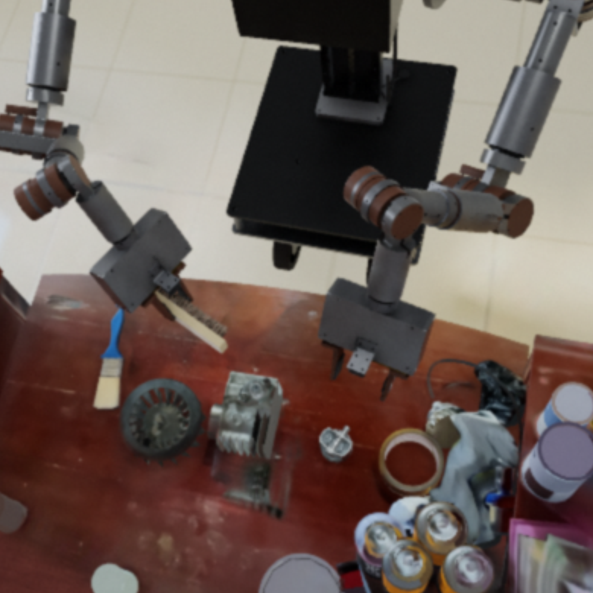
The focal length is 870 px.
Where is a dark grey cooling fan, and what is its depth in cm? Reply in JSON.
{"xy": [160, 443], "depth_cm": 138.1}
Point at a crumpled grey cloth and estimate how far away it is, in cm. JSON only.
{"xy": [478, 447], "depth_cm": 126.4}
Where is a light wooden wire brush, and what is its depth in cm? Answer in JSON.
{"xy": [189, 321], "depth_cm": 139.3}
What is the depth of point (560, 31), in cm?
128.1
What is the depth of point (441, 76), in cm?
218.7
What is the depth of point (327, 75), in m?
2.098
